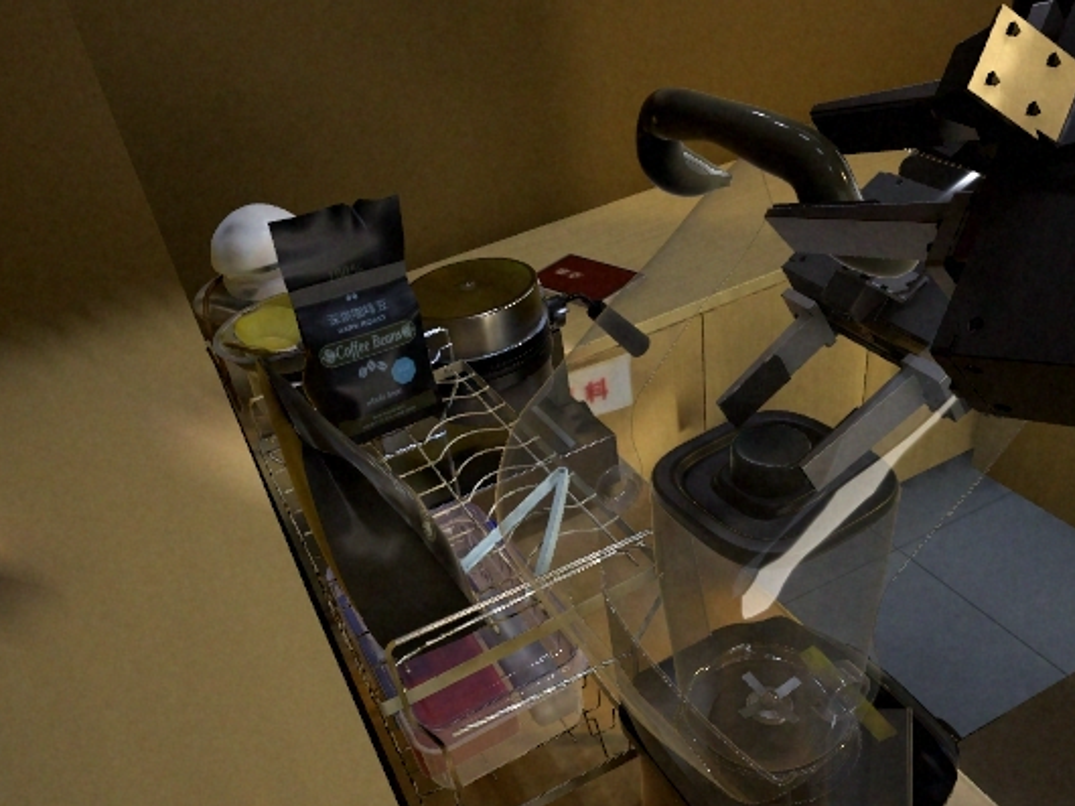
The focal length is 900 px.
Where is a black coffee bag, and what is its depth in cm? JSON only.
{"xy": [366, 289], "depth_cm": 85.8}
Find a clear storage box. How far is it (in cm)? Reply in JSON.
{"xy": [544, 717], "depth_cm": 76.1}
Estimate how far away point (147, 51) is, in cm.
152.0
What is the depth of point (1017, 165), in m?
0.269
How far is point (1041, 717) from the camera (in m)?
1.269
